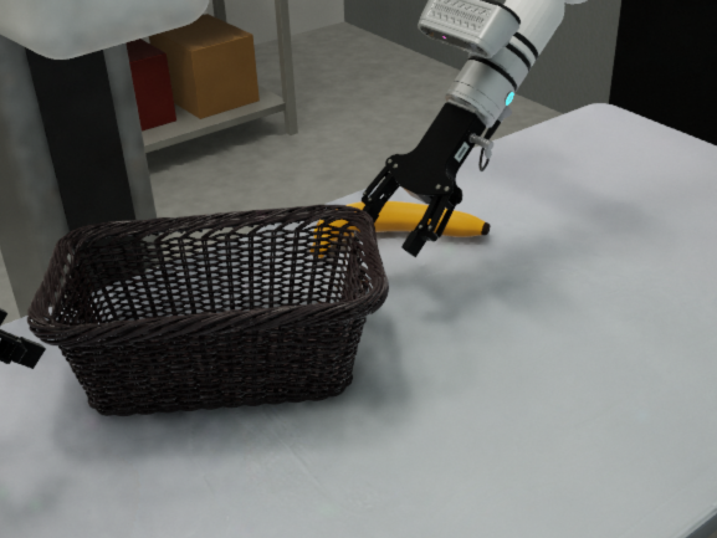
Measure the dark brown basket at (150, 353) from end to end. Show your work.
True size ≈ 28.3 cm
Opposite edges: (30, 326), (386, 297)
Size in the image = √((386 − 30)² + (326 − 297)²) = 357 px
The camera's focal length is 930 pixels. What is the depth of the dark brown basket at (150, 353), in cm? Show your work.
Distance = focal length × true size ÷ size in the image = 930 × 28.3 ÷ 357 = 73.7 cm
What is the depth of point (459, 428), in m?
0.79
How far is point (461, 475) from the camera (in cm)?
74.7
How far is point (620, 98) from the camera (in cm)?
228.4
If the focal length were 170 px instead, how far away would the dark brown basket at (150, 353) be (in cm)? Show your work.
Distance = focal length × true size ÷ size in the image = 170 × 28.3 ÷ 357 = 13.5 cm
